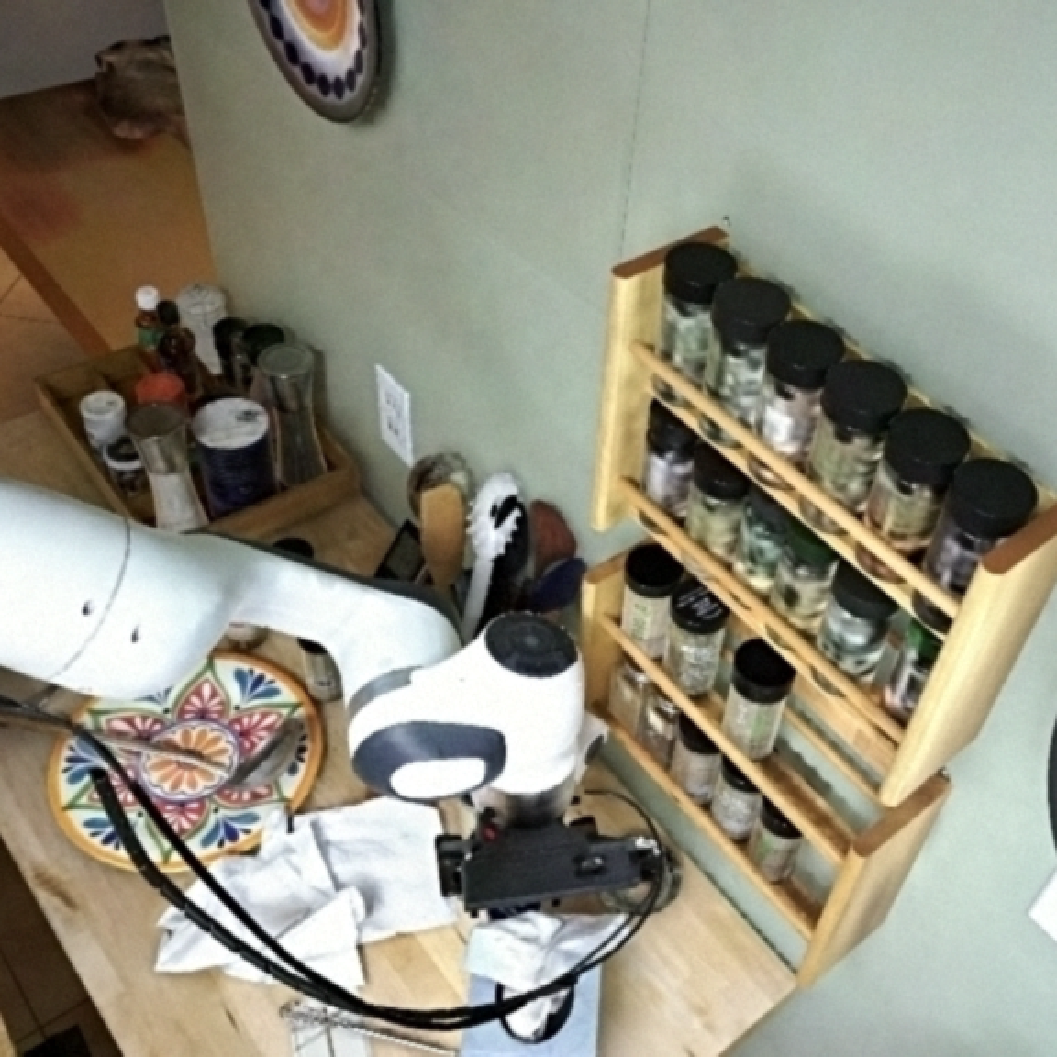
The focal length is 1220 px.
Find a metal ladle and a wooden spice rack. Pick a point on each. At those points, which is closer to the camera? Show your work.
Metal ladle: at (289, 733), depth ~ 123.9 cm
Wooden spice rack: at (1001, 606), depth ~ 68.0 cm
Comparison: 68.0 < 123.9
Closer: wooden spice rack
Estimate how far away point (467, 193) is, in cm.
107.3
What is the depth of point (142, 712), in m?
1.319
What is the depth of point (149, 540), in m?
0.757
